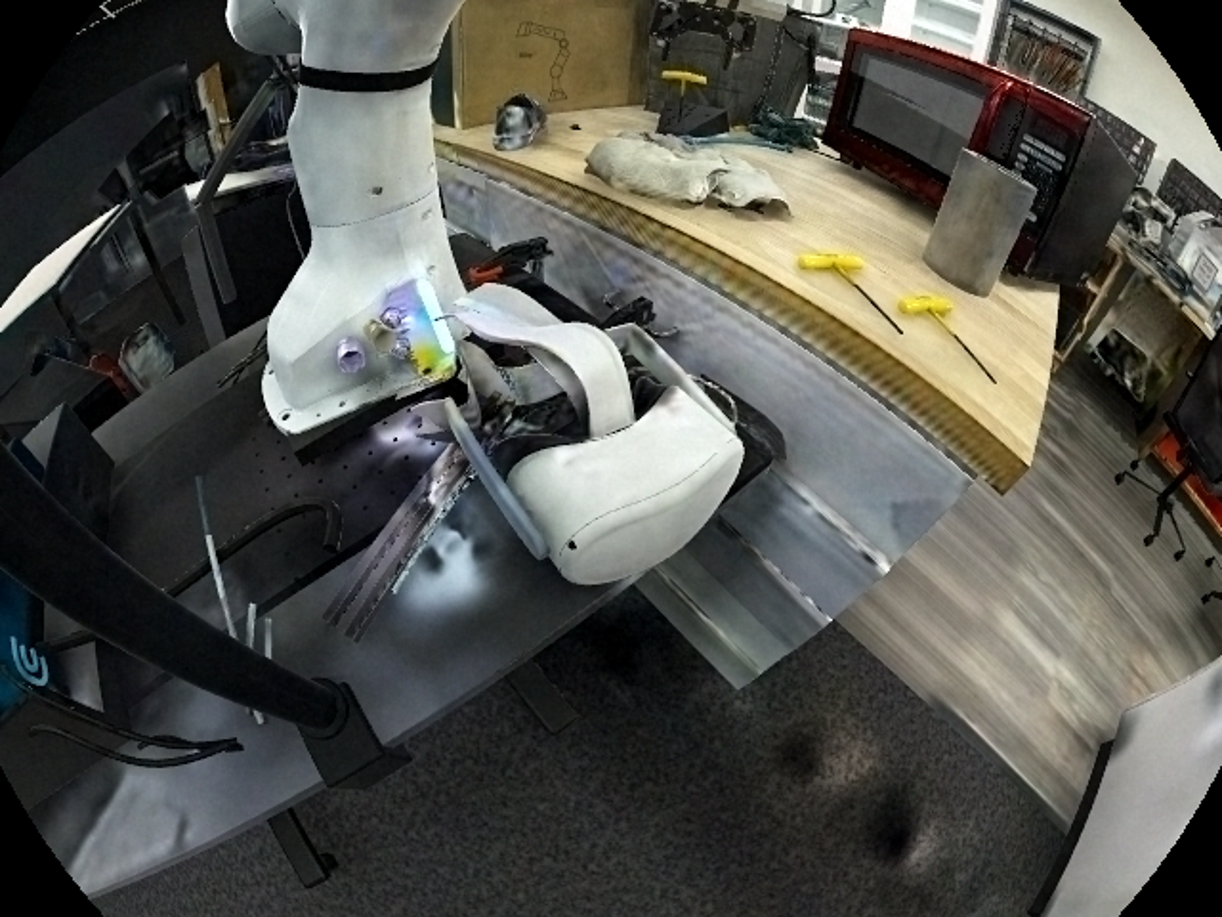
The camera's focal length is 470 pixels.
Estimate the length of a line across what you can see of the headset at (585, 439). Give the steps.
Real size ≈ 22.0 cm
Endpoints: (457, 311), (688, 542)
Size in pixels = √((688 - 457)² + (542 - 311)²) = 327 px
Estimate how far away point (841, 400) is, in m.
0.382
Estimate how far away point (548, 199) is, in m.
0.557
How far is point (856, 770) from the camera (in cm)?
80.1
